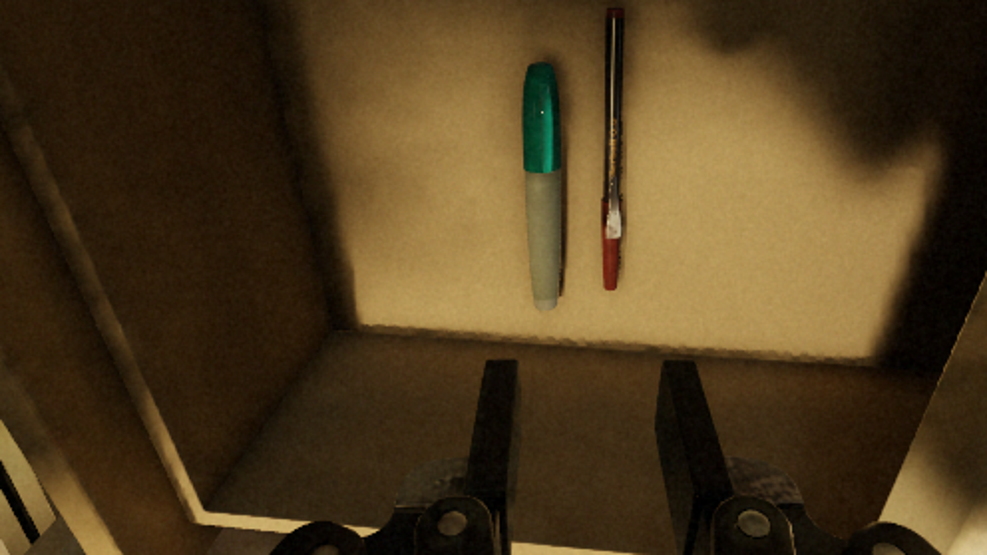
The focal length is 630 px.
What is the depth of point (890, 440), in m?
0.332
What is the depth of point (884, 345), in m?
0.375
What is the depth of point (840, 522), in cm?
28.8
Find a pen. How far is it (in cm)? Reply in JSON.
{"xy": [613, 132], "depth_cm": 31.3}
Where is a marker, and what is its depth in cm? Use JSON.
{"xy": [546, 150], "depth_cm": 31.2}
